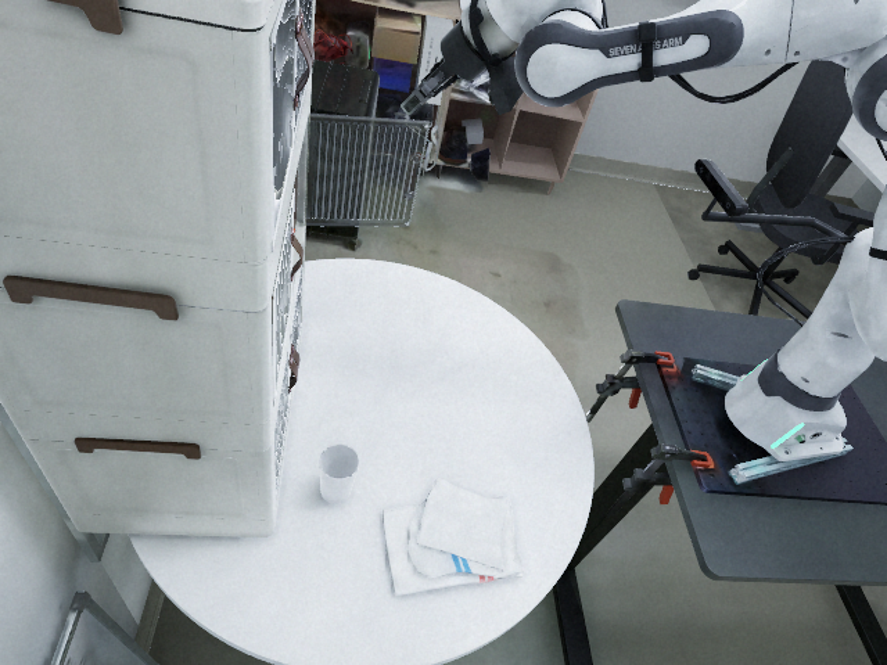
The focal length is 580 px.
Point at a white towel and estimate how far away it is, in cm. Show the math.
Pixel: (451, 521)
Edges: (410, 526), (501, 531)
Size in pixels = √((501 - 410)² + (531 - 526)²) = 91 px
Actual size ≈ 16.1 cm
Distance = focal length × actual size / size in pixels = 580 × 16.1 / 91 = 102.6 cm
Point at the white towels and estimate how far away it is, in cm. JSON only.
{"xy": [417, 582], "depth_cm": 93.9}
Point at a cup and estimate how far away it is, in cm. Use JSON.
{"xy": [337, 462], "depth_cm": 101.3}
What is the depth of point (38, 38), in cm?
37.8
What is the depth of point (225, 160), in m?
0.447
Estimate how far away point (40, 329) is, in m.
0.575
